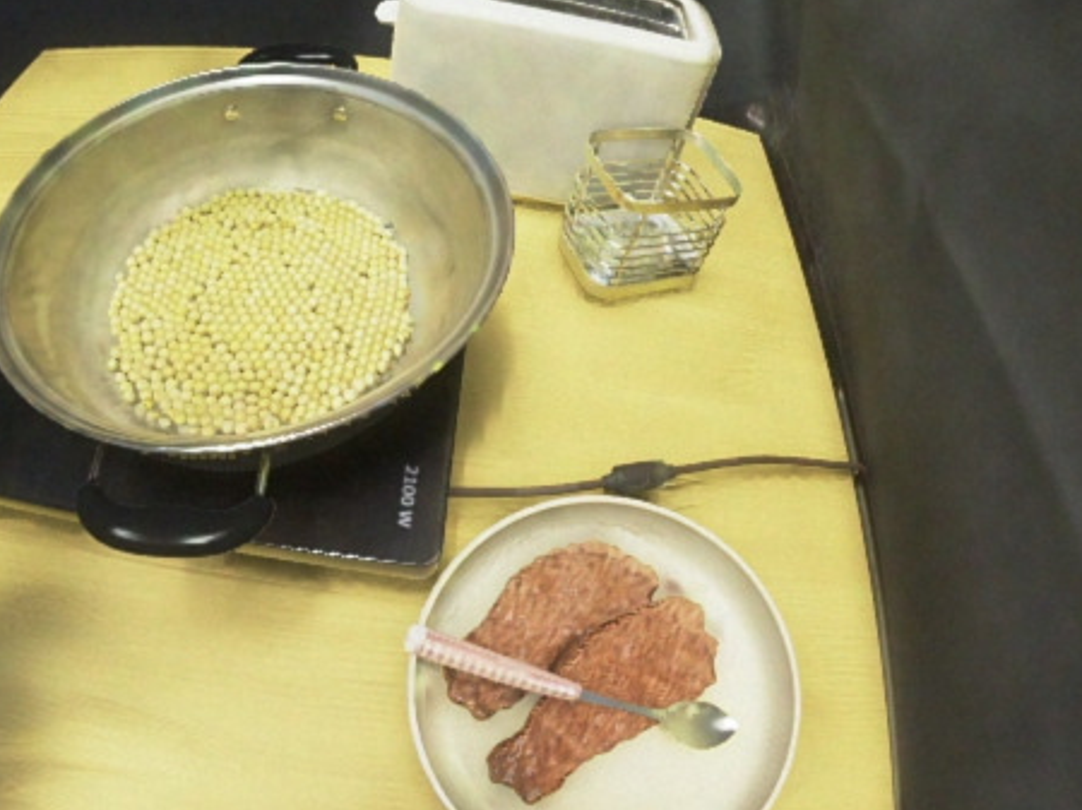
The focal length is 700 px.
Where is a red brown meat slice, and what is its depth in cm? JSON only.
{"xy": [566, 597], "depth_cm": 37.2}
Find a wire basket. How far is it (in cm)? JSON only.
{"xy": [647, 222], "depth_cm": 54.4}
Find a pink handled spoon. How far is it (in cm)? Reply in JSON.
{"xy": [691, 727], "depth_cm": 35.5}
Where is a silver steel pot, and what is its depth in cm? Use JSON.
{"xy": [128, 183], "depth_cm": 36.7}
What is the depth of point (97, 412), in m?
0.310
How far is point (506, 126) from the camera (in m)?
0.469
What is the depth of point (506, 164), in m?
0.500
